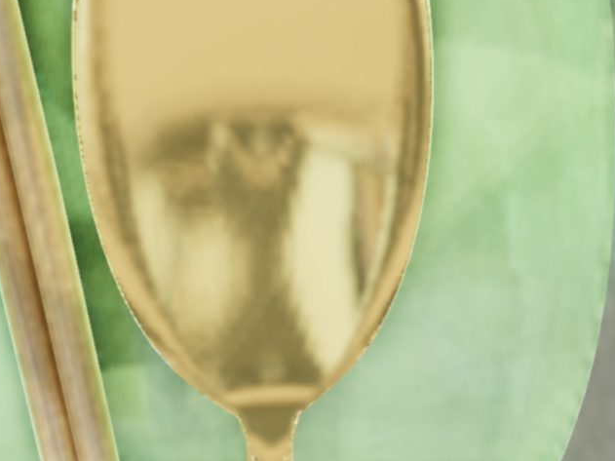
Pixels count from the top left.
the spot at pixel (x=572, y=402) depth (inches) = 4
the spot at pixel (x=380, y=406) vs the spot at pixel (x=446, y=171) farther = spot at pixel (x=380, y=406)
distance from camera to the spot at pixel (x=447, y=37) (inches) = 3
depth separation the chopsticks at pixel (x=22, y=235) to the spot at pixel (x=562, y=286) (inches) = 1
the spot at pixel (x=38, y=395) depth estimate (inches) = 3
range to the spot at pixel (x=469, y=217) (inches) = 3
